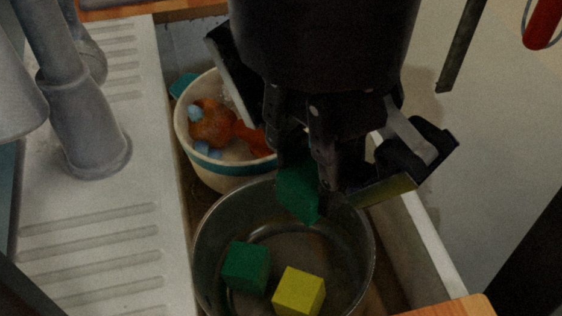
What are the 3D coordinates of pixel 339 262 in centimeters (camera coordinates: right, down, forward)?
(4.7, 8.4, 39.7)

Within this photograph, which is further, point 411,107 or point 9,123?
point 411,107

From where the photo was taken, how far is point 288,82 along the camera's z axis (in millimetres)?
187

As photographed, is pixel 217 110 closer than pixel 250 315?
No

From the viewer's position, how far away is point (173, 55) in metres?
0.504

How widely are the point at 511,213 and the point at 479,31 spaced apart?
60.4cm

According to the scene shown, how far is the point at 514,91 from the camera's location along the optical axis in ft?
4.032

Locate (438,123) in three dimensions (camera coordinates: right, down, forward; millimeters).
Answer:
(366, -79, 1162)

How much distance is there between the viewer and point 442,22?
4.630 feet

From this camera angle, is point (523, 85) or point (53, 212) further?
point (523, 85)

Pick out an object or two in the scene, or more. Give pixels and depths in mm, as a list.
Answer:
- yellow cube (304, 308): 345 mm
- green cube (256, 262): 372 mm

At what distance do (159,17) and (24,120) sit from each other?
1.010ft

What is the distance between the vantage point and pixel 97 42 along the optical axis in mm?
436

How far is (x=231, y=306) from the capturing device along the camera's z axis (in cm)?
38.6

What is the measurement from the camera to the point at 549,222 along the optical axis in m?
0.501

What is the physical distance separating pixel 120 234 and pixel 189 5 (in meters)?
0.249

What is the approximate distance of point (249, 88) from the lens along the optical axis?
0.280m

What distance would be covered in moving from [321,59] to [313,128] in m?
0.060
